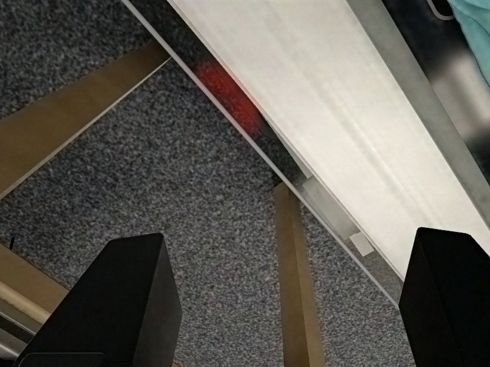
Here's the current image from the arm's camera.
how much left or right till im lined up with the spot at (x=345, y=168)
Right 0.020 m.
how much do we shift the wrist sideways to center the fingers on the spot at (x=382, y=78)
Right 0.031 m.
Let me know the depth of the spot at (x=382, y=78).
About 0.145 m.
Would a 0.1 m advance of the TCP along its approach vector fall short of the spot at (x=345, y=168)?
No.
